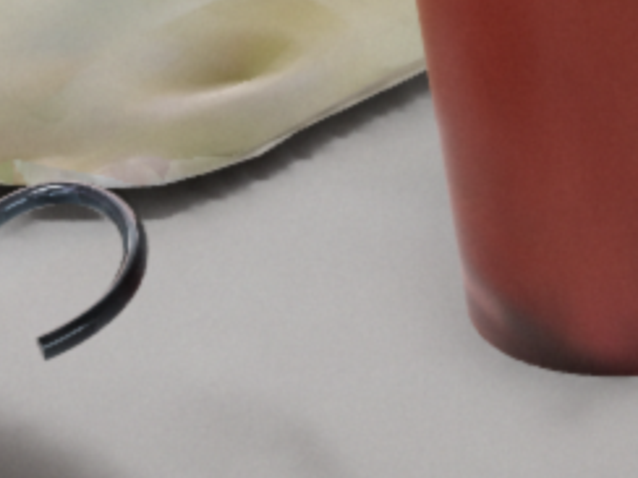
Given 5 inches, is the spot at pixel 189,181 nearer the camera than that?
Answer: no
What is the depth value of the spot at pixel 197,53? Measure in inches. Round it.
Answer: 13
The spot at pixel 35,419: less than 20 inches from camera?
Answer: yes
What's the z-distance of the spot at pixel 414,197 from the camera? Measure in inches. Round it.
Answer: 12
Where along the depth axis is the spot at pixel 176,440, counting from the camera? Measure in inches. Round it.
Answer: 11
